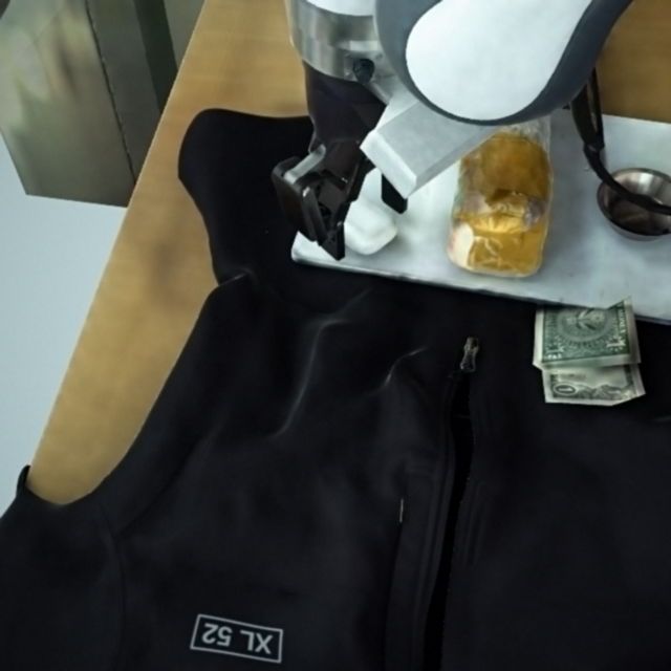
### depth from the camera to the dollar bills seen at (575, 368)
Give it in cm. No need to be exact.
Approximately 69cm.

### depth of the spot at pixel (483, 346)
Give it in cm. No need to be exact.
Approximately 72cm.

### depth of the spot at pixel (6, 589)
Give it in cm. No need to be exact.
Approximately 62cm.

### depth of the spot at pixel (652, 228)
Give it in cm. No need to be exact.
Approximately 76cm.

